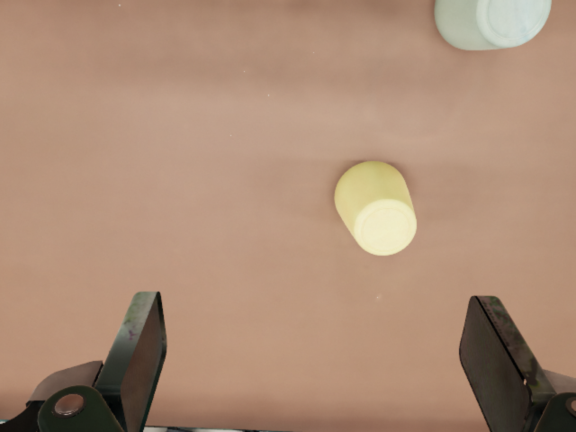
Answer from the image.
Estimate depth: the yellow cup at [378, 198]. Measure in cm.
45.0

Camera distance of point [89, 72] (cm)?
47.7

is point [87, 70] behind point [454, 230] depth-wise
No

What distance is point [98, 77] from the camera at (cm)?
47.9

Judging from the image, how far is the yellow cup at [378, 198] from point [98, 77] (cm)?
28.7

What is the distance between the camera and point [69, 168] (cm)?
51.5

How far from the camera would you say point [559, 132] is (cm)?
50.9

